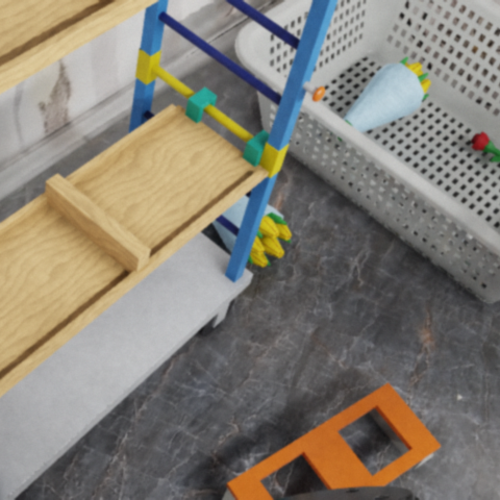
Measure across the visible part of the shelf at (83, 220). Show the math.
Actual size ~ 8.1 cm
Edge pixels: (49, 179), (136, 284)
Apparent size = sqrt((136 - 49)**2 + (284 - 179)**2) = 136 px
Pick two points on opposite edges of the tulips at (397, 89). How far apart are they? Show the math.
Actual size ~ 8.6 cm
Edge pixels: (367, 131), (418, 62)
Apparent size = sqrt((418 - 367)**2 + (131 - 62)**2) = 86 px
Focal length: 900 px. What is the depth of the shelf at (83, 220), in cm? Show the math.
Depth = focal length * actual size / apparent size = 900 * 8.1 / 136 = 53.6 cm
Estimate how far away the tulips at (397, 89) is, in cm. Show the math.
Depth = focal length * actual size / apparent size = 900 * 8.6 / 86 = 90.0 cm
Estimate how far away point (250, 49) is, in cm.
78.3
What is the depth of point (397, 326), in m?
0.768
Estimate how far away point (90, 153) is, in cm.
82.7
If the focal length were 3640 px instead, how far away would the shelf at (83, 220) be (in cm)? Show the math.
Depth = focal length * actual size / apparent size = 3640 * 8.1 / 136 = 216.8 cm
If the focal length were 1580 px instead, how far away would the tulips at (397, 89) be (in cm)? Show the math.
Depth = focal length * actual size / apparent size = 1580 * 8.6 / 86 = 158.0 cm
